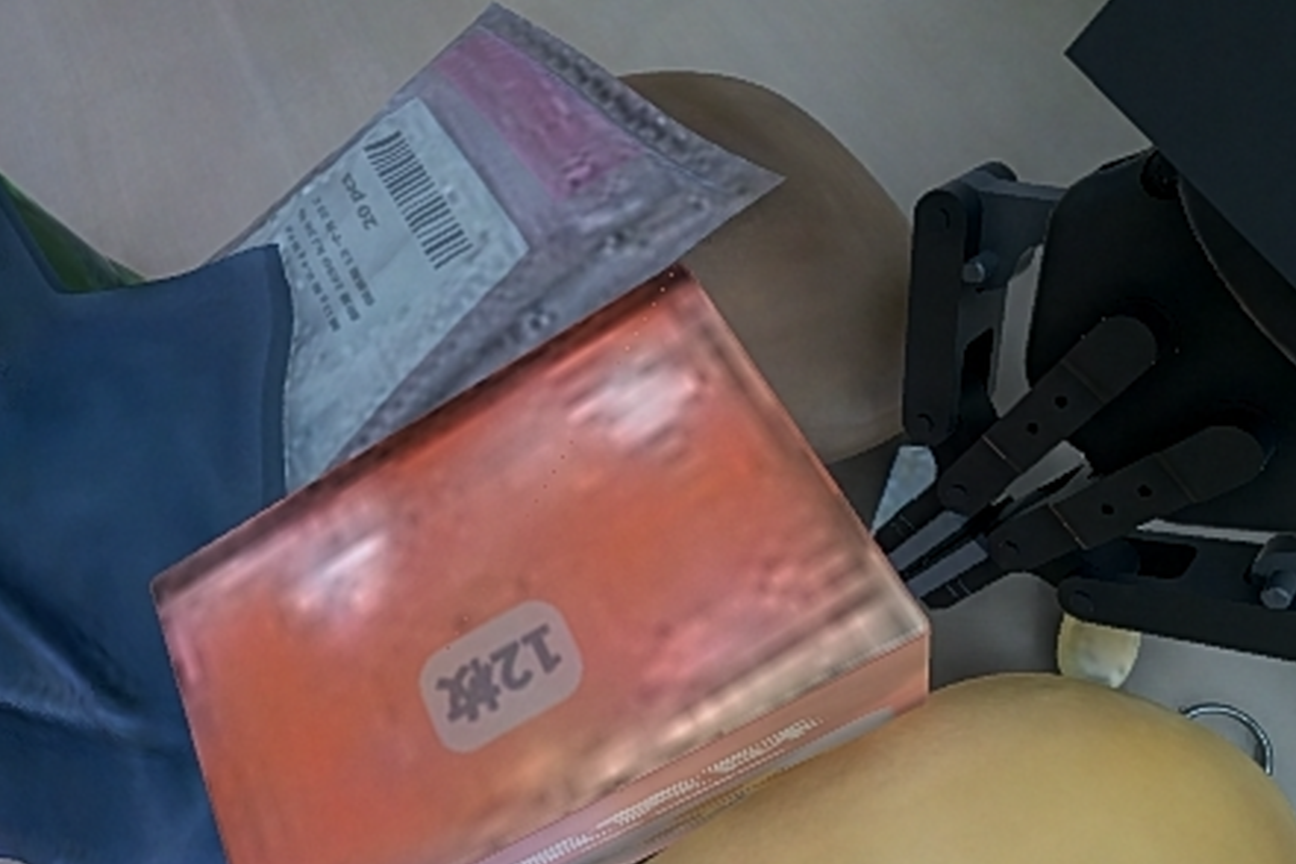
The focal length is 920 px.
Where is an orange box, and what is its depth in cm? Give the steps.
Location: (401, 665)
Endpoints: (219, 831), (825, 467)
Apparent span = sqrt((825 - 219)**2 + (831 - 467)**2) = 707 px
Actual span ~ 9.6 cm
Distance from the camera = focal length * actual span / apparent span = 920 * 9.6 / 707 = 12.5 cm
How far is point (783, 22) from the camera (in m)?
0.35
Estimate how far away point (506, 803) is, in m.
0.12
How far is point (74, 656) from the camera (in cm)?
22.6
